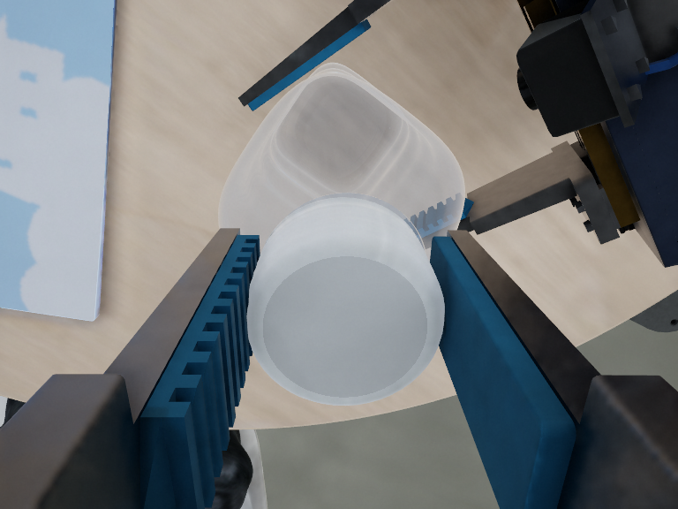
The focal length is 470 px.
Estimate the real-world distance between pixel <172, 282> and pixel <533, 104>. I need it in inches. 10.4 in.
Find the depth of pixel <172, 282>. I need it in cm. 31.8 cm.
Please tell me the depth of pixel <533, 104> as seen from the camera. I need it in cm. 12.1 cm.
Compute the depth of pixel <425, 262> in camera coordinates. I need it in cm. 7.3 cm.
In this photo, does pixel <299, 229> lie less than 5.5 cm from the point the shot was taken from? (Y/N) N.
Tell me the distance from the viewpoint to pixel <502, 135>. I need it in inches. 11.1 in.
